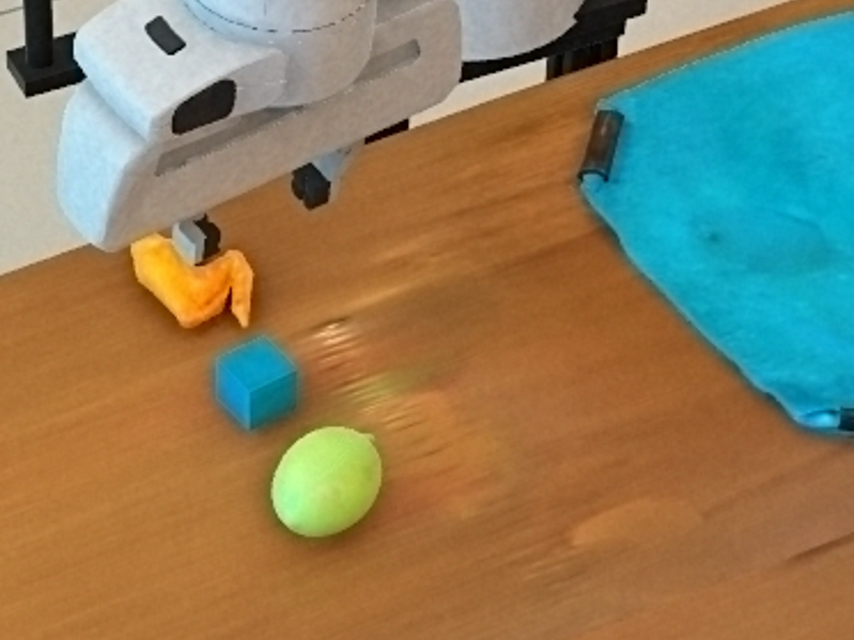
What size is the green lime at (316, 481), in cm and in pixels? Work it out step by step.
Actual span: about 5.0 cm
Endpoints: (273, 481), (380, 481)
Span in pixels = 380 - 273 = 107 px
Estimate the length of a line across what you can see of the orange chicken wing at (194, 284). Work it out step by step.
Actual span: about 5.6 cm
Endpoints: (137, 276), (249, 292)
Span in pixels = sqrt((249 - 137)^2 + (292 - 276)^2) = 113 px
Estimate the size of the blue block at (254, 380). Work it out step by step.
Actual span: about 3.8 cm
Endpoints: (238, 347), (274, 419)
Span in pixels = sqrt((274 - 238)^2 + (419 - 347)^2) = 80 px
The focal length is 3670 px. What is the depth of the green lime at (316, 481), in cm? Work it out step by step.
Depth = focal length * actual span / span in pixels = 3670 * 5.0 / 107 = 171.5 cm
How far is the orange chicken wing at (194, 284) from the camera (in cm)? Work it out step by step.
Depth = focal length * actual span / span in pixels = 3670 * 5.6 / 113 = 181.9 cm
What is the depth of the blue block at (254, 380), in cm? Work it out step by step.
Depth = focal length * actual span / span in pixels = 3670 * 3.8 / 80 = 174.3 cm
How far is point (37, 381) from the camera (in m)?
1.796
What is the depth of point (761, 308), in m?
1.819
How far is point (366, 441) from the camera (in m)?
1.707
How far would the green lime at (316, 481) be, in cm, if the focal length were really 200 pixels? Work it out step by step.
Depth = focal length * actual span / span in pixels = 200 * 5.0 / 107 = 9.3 cm
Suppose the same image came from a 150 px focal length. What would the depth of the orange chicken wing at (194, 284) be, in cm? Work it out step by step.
Depth = focal length * actual span / span in pixels = 150 * 5.6 / 113 = 7.4 cm
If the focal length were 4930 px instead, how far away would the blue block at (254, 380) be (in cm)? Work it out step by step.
Depth = focal length * actual span / span in pixels = 4930 * 3.8 / 80 = 234.2 cm
